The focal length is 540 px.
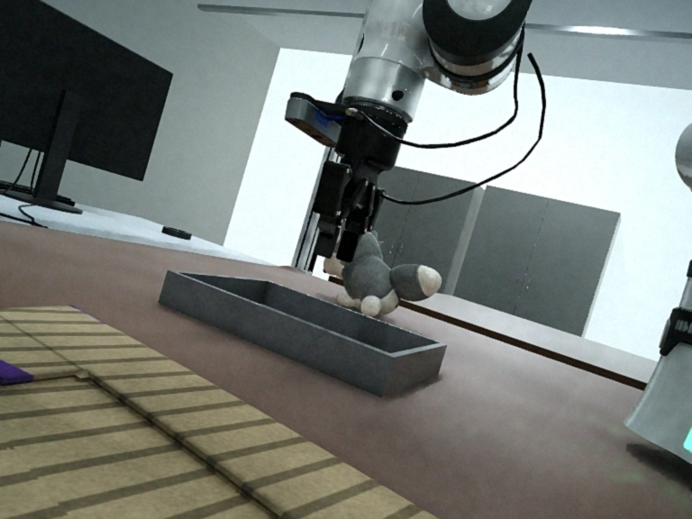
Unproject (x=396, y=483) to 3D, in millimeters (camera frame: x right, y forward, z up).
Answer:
(30, 318, -133)

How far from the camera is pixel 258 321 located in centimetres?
55.1

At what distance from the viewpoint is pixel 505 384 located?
2.469 feet

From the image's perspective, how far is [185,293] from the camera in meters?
0.593

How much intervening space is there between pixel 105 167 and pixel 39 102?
25.3cm

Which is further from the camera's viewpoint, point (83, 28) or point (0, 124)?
point (83, 28)

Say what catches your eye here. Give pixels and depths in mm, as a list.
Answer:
- box (230,299): 568 mm

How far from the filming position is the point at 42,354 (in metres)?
0.328

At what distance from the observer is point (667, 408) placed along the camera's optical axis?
538mm

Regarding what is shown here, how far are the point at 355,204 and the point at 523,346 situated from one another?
1079mm

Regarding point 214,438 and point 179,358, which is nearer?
point 214,438

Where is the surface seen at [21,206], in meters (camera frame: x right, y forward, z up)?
(-0.705, 1.164, 0.114)

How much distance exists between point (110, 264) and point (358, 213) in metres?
0.374

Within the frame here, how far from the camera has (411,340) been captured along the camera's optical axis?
0.692 meters

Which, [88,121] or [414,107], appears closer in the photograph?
[414,107]

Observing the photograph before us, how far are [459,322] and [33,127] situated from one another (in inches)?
49.98

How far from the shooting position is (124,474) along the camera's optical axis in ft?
0.760

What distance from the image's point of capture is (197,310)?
58.4 centimetres
